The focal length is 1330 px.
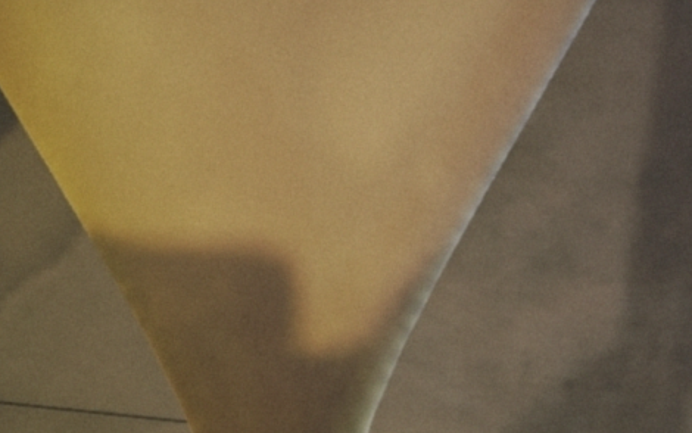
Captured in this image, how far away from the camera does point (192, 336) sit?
98 mm

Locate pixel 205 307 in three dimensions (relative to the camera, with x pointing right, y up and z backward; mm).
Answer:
(-10, -7, -96)

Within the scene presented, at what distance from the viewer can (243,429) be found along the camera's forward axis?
0.330 feet

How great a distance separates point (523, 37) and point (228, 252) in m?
0.026

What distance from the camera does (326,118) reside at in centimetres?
9.0

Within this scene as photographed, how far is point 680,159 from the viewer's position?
8.24 inches

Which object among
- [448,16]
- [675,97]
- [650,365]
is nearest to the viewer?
[448,16]

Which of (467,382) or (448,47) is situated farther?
(467,382)

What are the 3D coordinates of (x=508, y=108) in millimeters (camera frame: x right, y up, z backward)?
(11, 7, -88)

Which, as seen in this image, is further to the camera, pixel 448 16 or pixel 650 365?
pixel 650 365

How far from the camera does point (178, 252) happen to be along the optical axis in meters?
0.095

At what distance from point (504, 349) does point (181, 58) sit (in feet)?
0.486

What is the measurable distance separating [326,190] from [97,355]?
5.74 inches

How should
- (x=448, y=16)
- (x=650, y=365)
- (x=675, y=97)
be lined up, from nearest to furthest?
(x=448, y=16)
(x=675, y=97)
(x=650, y=365)

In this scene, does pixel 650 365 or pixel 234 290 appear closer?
pixel 234 290

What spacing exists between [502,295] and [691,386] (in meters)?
0.040

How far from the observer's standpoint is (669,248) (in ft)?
0.715

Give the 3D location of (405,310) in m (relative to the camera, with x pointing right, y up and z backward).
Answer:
(0.004, -0.007, -0.095)

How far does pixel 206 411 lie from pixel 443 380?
0.135 m

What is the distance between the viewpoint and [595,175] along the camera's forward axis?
0.692ft

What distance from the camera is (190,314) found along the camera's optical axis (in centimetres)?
9.7

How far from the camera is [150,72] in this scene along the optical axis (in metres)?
0.090

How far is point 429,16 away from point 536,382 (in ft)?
0.509
